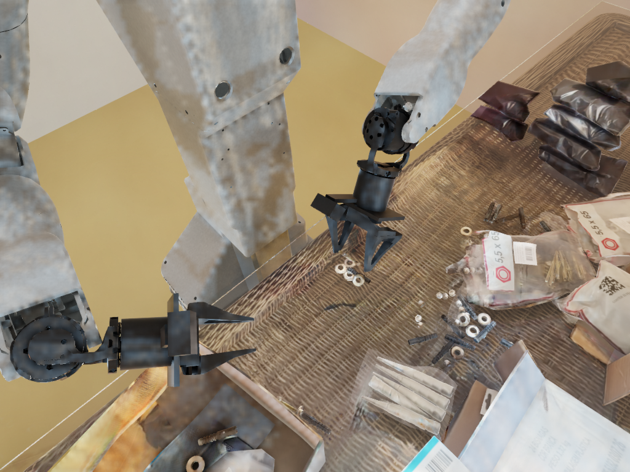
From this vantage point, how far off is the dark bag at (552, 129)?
94.3 cm
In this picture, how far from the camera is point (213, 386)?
65.9 cm
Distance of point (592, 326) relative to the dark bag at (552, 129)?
43.8 cm
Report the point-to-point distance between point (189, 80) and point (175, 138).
27.0 cm
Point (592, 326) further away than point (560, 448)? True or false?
True
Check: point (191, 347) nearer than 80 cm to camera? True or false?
True
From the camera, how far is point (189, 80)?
62.3 cm
